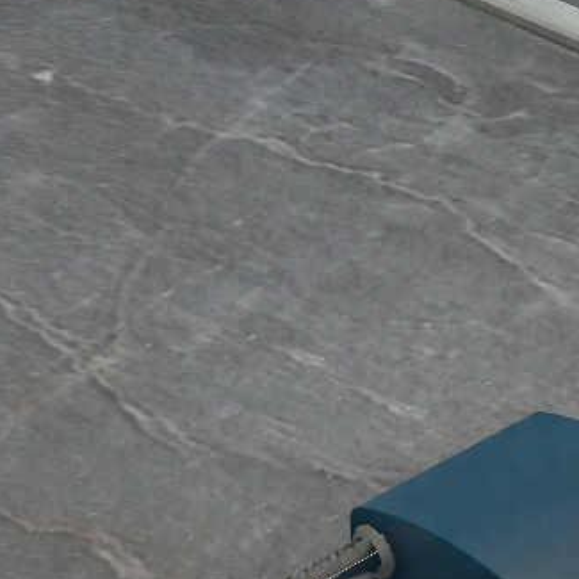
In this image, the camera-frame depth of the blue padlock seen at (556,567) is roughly 39 centimetres.
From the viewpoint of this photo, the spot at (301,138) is 54 centimetres away.
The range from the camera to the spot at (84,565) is 42 centimetres.
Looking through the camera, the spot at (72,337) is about 48 centimetres away.
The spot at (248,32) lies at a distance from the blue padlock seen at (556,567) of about 21 centimetres.
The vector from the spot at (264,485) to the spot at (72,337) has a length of 5 centimetres.
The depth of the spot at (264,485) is 44 centimetres.
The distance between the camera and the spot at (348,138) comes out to 54 centimetres.
